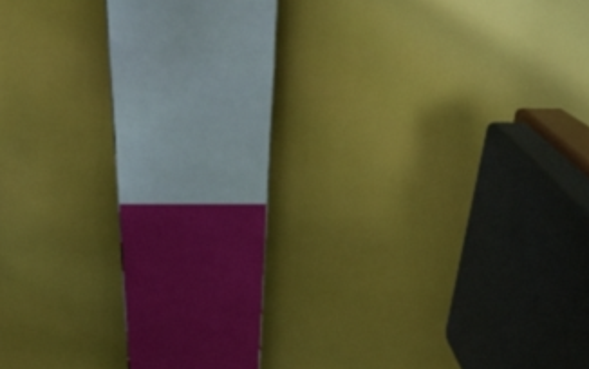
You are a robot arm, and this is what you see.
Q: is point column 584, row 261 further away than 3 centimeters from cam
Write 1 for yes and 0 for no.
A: 1
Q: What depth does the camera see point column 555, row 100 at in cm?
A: 9.1 centimeters
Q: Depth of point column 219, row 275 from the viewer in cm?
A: 9.3 centimeters
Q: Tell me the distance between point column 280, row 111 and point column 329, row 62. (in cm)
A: 0.9 centimeters
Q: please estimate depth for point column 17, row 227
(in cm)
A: 9.0 centimeters
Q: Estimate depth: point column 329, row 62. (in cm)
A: 8.5 centimeters
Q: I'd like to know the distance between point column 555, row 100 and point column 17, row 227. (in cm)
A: 7.3 centimeters
